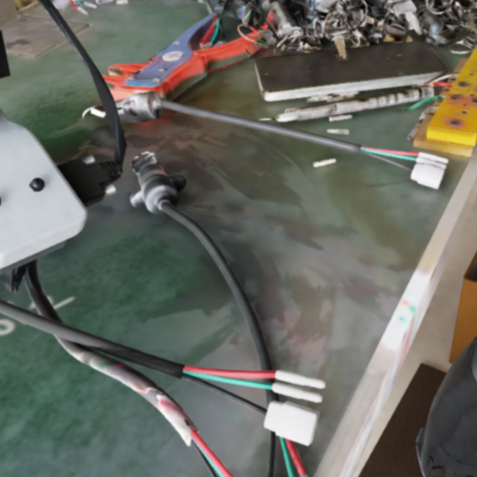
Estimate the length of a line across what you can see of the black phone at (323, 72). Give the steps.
Actual size ≈ 17.3 cm
Edges: (257, 80), (441, 60)
Size in the image = sqrt((441 - 257)^2 + (80 - 60)^2) = 185 px
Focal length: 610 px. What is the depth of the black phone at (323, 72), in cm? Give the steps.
Distance = focal length * actual size / size in the image = 610 * 17.3 / 185 = 57.0 cm
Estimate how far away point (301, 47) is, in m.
0.617
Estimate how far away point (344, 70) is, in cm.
57.6
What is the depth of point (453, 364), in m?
0.696
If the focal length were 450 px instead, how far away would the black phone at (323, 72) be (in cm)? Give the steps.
Distance = focal length * actual size / size in the image = 450 * 17.3 / 185 = 42.1 cm
